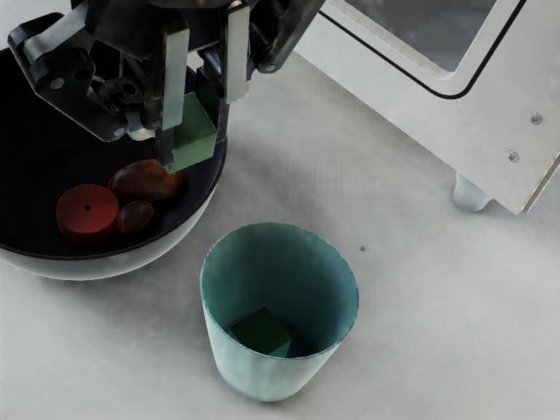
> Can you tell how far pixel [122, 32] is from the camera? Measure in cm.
The photo places pixel [122, 32] at a depth of 27.7 cm.
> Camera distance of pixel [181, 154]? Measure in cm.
Pixel [181, 154] lies at roughly 36.7 cm from the camera.
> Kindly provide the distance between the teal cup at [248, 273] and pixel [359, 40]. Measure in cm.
The distance of the teal cup at [248, 273] from pixel [359, 40] is about 15.3 cm.
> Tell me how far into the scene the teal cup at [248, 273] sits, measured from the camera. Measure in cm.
The range from the camera to the teal cup at [248, 273] is 42.9 cm.
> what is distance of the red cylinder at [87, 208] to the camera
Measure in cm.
From where the picture was taken, the red cylinder at [87, 208] is about 47.5 cm away.
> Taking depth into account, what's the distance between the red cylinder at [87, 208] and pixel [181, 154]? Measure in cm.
The distance of the red cylinder at [87, 208] from pixel [181, 154] is about 13.2 cm.
